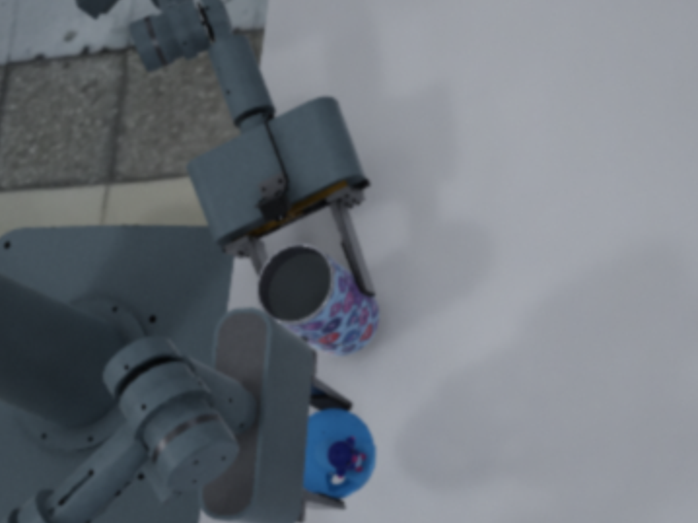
From the viewpoint of this photo, the blue printed tumbler seen at 304,269 is 127 centimeters away.
Of the surface at 34,154 and the surface at 255,516, the camera is farther from the surface at 34,154.
Seen from the camera, of the surface at 47,333 and the surface at 123,30 the further one is the surface at 123,30.
